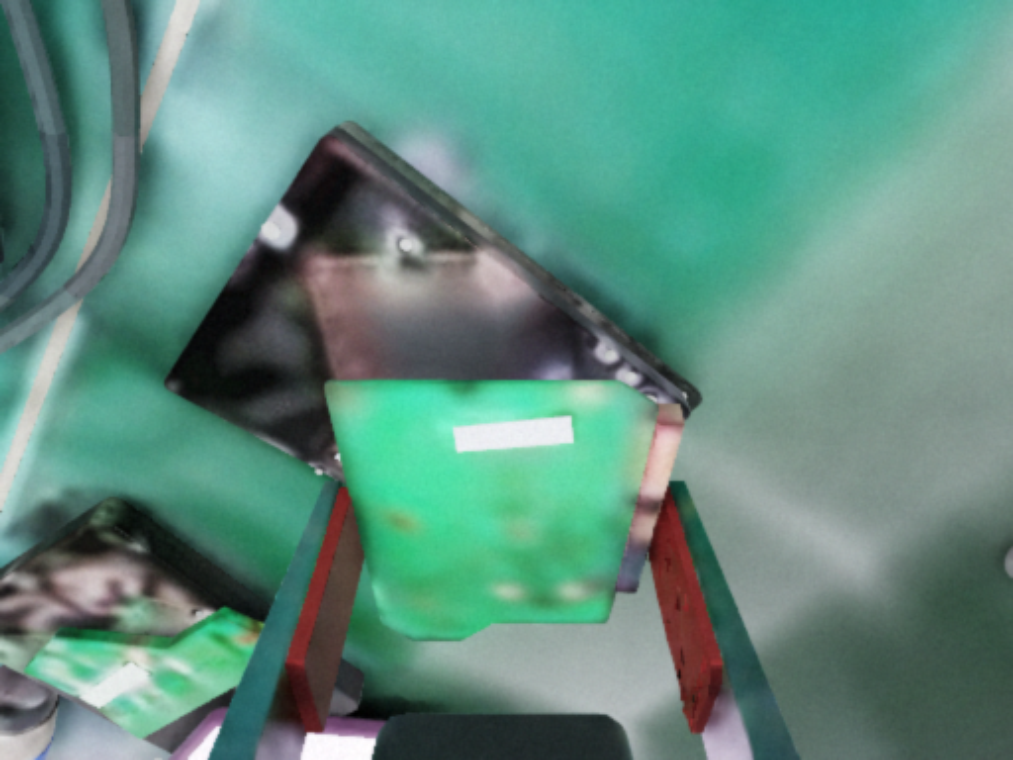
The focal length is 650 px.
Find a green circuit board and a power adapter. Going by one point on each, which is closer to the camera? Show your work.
Green circuit board: at (580, 462), depth: about 12.9 cm
Power adapter: at (119, 137), depth: about 16.5 cm
Depths: 12.9 < 16.5
Closer to the camera: green circuit board
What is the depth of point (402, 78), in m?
0.167
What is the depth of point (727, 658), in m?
0.105
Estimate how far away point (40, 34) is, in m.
0.157
